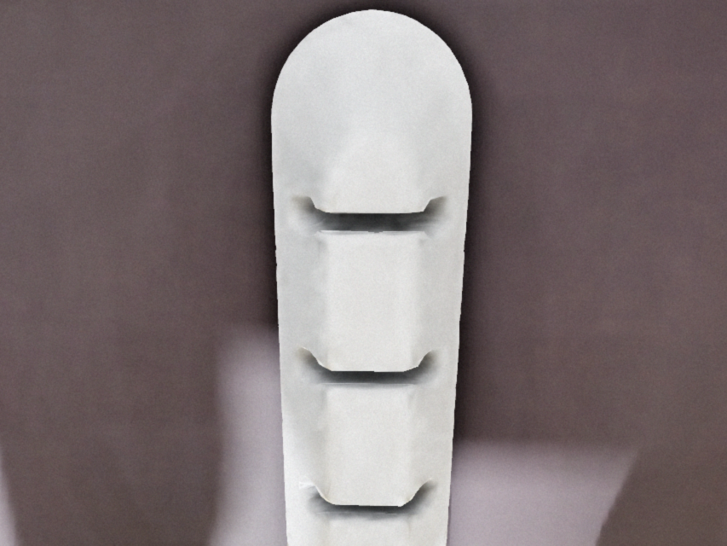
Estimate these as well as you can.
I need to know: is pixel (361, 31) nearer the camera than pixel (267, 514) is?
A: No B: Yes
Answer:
B
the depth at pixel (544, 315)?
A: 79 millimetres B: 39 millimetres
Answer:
A
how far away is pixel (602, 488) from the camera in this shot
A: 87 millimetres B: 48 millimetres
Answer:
A
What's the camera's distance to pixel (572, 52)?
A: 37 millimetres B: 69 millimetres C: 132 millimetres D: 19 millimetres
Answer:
B
